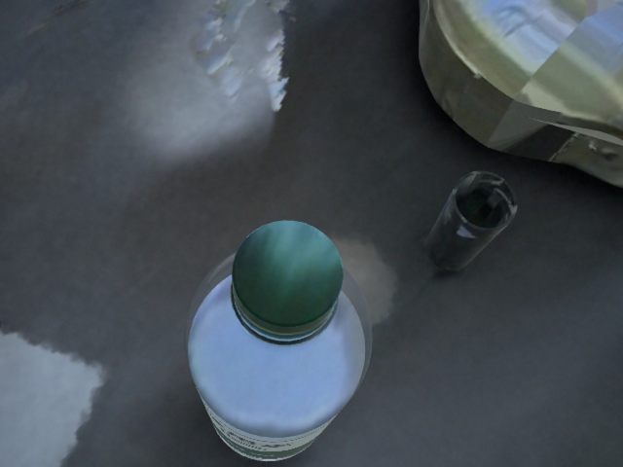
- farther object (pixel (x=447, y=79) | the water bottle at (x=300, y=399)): pixel (x=447, y=79)
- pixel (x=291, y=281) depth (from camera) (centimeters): 19.7
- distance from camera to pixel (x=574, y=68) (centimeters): 41.3
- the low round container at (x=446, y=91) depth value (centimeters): 45.4
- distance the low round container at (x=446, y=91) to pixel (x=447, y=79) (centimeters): 1.2
